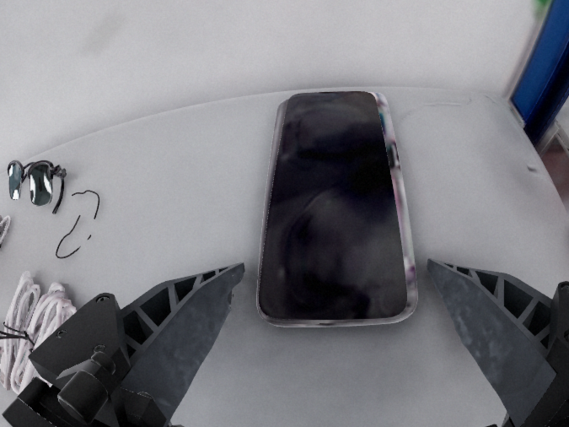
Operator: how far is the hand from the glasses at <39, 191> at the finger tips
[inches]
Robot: 10.3
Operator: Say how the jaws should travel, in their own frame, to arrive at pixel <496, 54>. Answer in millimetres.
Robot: right: 128, up: 130, forward: 87
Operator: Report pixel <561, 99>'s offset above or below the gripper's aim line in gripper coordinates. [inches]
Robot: up: 4.1
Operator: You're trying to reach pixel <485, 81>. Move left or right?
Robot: right
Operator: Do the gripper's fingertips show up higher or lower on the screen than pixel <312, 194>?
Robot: lower
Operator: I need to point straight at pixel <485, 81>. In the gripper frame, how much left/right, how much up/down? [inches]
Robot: right: 5.0, up: 4.3
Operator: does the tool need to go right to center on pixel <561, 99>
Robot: yes
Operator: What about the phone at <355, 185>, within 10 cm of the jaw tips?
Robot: yes
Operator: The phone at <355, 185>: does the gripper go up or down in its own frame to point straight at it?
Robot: up
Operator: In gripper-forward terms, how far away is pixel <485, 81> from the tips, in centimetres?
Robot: 10.7
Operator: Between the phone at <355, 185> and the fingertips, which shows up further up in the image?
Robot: the phone at <355, 185>
